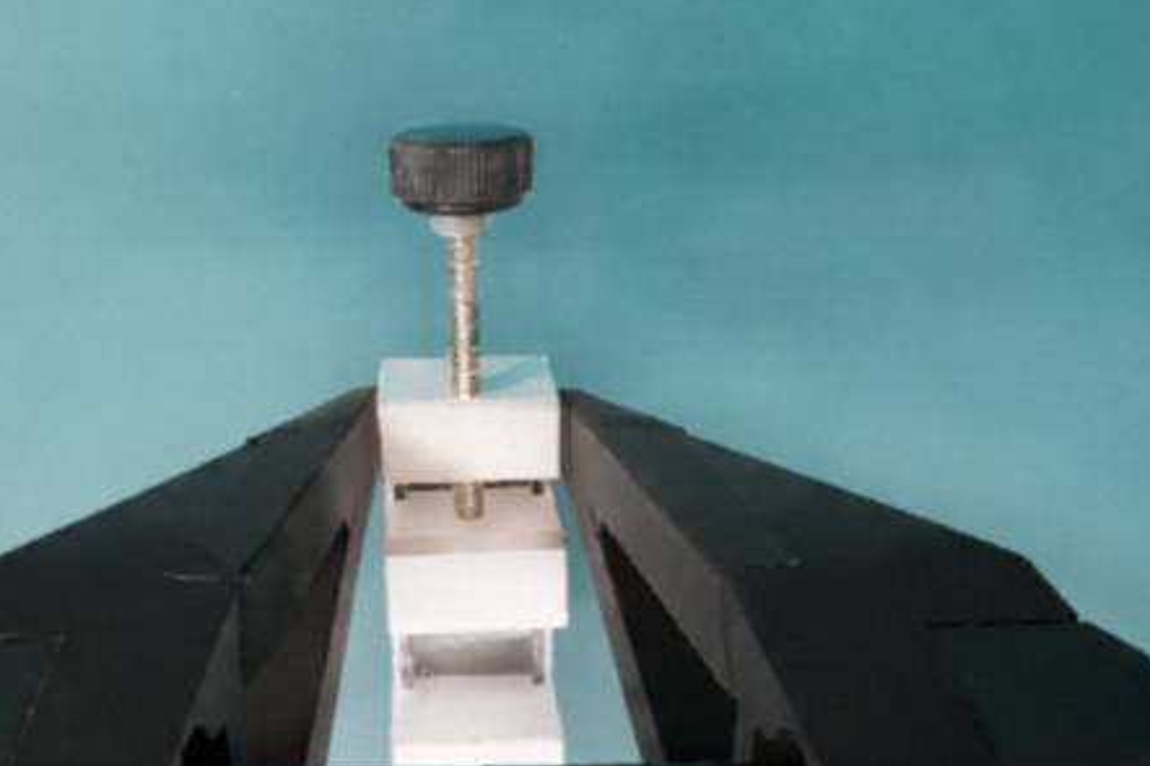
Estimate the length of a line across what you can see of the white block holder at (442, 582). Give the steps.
Physical size ≈ 2.5 cm
Opposite edges: (379, 448), (560, 441)
Size in pixels = √((560 - 379)² + (448 - 441)²) = 181 px
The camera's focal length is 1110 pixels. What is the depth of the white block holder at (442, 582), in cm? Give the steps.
Distance = focal length × physical size / size in pixels = 1110 × 2.5 / 181 = 15.3 cm
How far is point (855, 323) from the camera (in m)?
0.20
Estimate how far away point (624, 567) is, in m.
0.14
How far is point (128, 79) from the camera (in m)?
0.21
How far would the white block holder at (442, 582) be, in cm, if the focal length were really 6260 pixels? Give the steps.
Distance = focal length × physical size / size in pixels = 6260 × 2.5 / 181 = 86.5 cm
